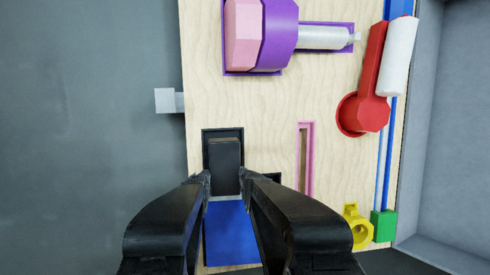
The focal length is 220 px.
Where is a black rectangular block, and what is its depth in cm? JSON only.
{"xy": [226, 178], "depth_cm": 14.2}
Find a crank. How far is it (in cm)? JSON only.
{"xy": [388, 60], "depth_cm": 14.1}
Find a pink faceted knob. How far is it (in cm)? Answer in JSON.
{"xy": [243, 29], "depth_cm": 11.8}
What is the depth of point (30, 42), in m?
0.147
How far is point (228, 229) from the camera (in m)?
0.158
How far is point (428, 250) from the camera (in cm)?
18.6
